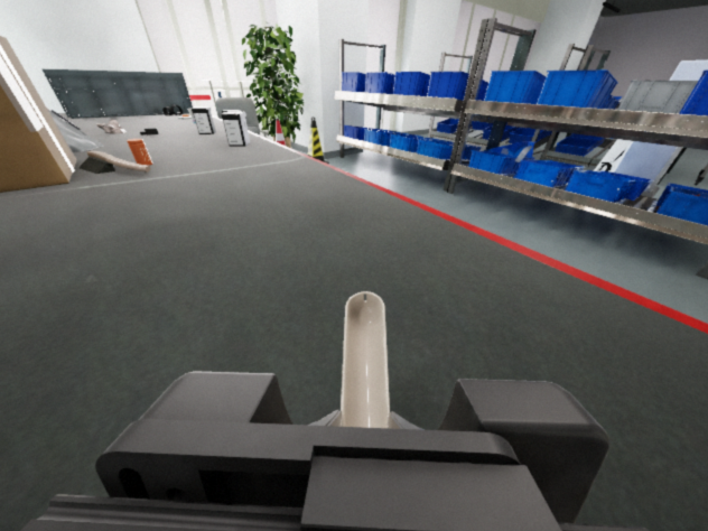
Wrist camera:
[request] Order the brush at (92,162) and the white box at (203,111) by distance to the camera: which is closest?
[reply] The brush
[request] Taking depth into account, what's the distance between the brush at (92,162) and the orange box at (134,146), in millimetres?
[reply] 148 mm
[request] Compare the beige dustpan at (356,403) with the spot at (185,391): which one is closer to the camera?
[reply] The spot at (185,391)
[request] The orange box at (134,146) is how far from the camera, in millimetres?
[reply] 853 mm
